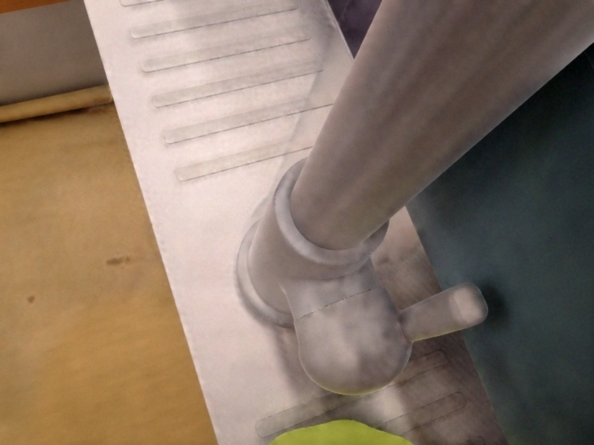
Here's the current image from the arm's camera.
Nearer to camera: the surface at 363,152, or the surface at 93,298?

the surface at 363,152

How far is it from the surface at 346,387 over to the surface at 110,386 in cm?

17.4 cm

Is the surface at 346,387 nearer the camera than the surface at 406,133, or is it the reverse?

the surface at 406,133

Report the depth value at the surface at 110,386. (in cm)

28.3 cm

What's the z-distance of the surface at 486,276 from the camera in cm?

13.5 cm

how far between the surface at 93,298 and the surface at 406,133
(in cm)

26.0 cm

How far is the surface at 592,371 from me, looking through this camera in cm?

10.1 cm

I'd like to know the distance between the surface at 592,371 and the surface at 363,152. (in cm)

6.2 cm

